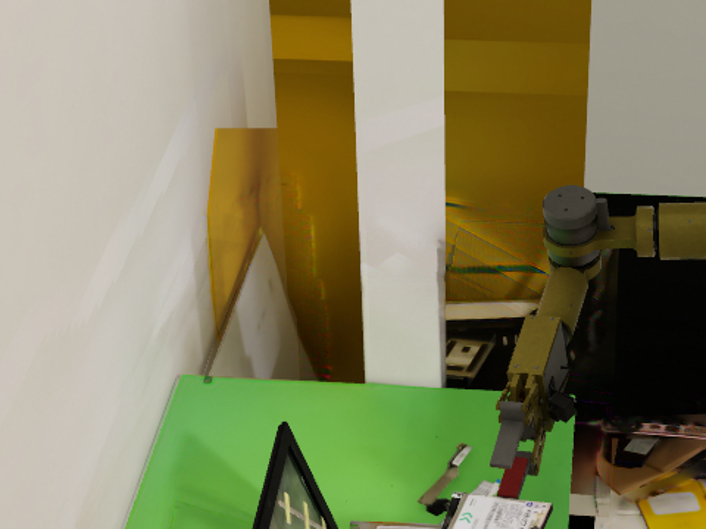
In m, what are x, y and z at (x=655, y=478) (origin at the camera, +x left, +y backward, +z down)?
(-0.406, -2.469, 0.288)

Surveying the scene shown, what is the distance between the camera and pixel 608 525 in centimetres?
248.8

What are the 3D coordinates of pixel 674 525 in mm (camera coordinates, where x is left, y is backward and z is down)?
(-432, -2470, 351)

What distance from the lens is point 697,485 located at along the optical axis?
253.8cm

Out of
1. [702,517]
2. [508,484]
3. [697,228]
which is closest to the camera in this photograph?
[508,484]

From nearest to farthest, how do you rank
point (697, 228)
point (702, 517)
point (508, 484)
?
point (508, 484) → point (697, 228) → point (702, 517)

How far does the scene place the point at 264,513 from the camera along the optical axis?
6.145 feet

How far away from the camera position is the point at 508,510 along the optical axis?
6.314 feet

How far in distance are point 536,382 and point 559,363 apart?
0.240ft

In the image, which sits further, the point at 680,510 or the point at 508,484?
the point at 680,510

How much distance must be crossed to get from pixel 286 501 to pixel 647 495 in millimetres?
760

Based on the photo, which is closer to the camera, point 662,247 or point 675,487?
point 662,247

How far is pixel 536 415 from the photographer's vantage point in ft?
6.649

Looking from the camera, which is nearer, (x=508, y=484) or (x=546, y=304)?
(x=508, y=484)

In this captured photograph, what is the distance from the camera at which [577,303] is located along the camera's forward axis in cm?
213.6

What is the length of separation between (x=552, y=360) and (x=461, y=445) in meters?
0.242

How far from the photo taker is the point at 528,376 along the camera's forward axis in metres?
2.011

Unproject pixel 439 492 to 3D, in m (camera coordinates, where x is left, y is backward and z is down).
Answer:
(-0.101, -2.157, 0.269)

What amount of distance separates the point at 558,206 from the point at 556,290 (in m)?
0.098

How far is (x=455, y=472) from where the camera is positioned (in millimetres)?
2193

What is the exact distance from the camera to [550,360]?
2041 mm

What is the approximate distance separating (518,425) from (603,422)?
59.4cm

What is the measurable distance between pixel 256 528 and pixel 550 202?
0.560 meters
